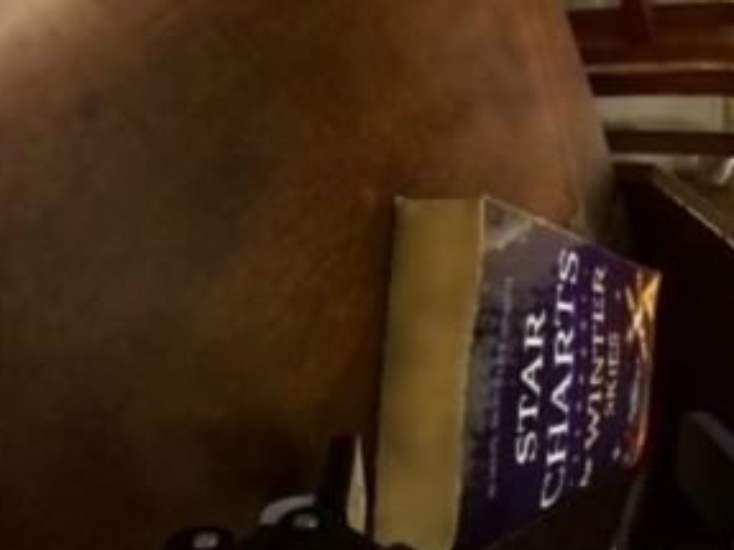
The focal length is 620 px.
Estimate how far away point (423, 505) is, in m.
0.172
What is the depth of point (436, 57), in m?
0.183
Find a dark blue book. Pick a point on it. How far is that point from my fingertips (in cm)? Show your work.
Where the fingertips would meet: at (518, 438), depth ≈ 17.1 cm
Dark blue book: at (469, 354), depth ≈ 16.2 cm
Forward = object depth − fingertip depth = 16.2 − 17.1 = -0.9 cm
Right of the fingertips ≈ -1.4 cm
Down from the fingertips ≈ -2.3 cm
Total distance = √(forward² + right² + down²) = √((-0.9)² + (-1.4)² + (-2.3)²) = 2.8 cm
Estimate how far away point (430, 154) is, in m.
0.187
